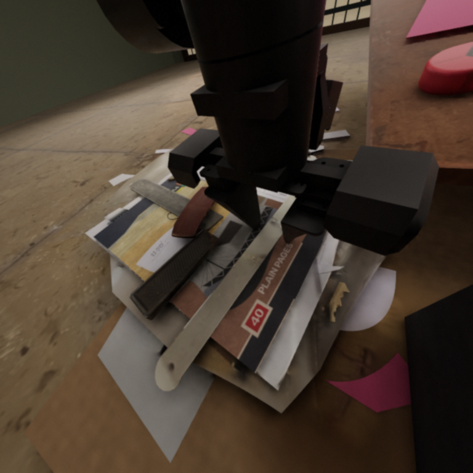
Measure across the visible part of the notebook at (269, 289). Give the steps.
True size ≈ 4.4 cm
Edge pixels: (250, 279), (293, 302)
Size in the image = √((293 − 250)² + (302 − 279)²) = 49 px
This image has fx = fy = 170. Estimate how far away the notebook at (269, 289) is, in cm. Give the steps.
Distance from the camera = focal length × true size ÷ size in the image = 170 × 4.4 ÷ 49 = 15.3 cm
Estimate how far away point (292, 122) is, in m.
0.09
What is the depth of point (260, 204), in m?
0.24
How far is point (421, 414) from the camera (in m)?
0.12
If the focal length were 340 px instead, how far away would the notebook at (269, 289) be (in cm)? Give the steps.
Distance from the camera = focal length × true size ÷ size in the image = 340 × 4.4 ÷ 49 = 30.5 cm
